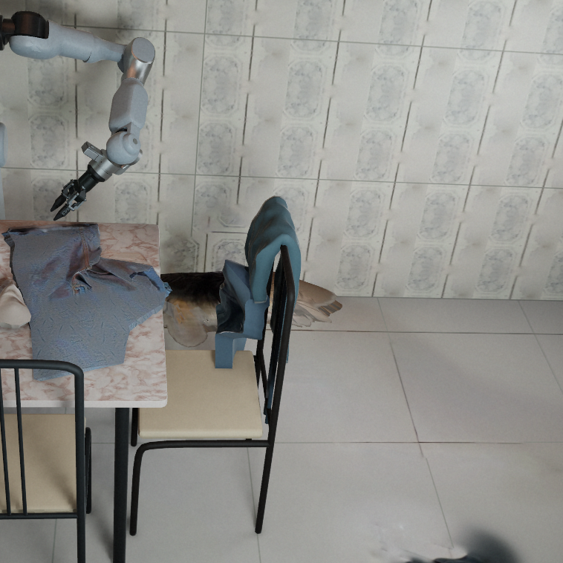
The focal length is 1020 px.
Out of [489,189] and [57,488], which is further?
[489,189]

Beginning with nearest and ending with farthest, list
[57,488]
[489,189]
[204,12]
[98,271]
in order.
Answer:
[57,488]
[98,271]
[204,12]
[489,189]

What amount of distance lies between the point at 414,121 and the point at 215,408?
4.713 ft

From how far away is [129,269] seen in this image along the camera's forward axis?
294.4 centimetres

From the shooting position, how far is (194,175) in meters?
3.83

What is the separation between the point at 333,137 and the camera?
3800 millimetres

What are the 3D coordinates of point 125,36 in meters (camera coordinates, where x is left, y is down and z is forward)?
(0.535, -0.837, 3.477)

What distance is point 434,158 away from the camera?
390.2 cm

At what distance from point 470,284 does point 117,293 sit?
1.92 metres

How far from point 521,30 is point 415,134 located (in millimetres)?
533

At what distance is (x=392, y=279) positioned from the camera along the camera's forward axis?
4.23 m

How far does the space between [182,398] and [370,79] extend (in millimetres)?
1404

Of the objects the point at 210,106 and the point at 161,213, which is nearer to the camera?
the point at 210,106

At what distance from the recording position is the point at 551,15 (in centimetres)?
360.2

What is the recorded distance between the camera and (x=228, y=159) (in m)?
3.81

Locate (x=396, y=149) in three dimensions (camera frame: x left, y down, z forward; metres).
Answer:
(-0.436, -0.501, 3.860)

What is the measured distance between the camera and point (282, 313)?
280.2 centimetres
